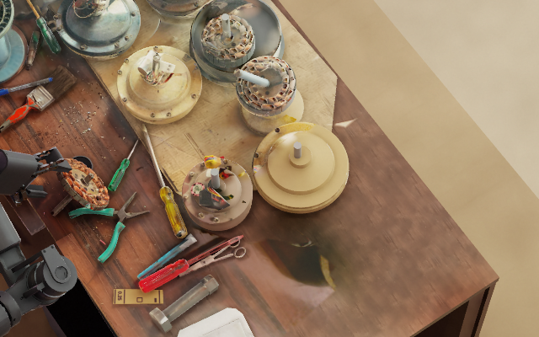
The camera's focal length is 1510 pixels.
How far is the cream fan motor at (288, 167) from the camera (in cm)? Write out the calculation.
True size ≈ 19.8 cm
Endpoints: (252, 167), (348, 167)
Size in the image = 348 - 252 = 96 px
Depth = focal length · true size / size in the image = 1510 · 19.8 / 96 = 311.4 cm
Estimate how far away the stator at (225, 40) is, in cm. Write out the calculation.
True size ≈ 11.5 cm
Endpoints: (201, 40), (255, 40)
Size in the image = 255 - 201 = 54 px
Depth = focal length · true size / size in the image = 1510 · 11.5 / 54 = 321.6 cm
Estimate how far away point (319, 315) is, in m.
3.014
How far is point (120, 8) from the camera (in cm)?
324.4
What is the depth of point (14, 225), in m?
3.942
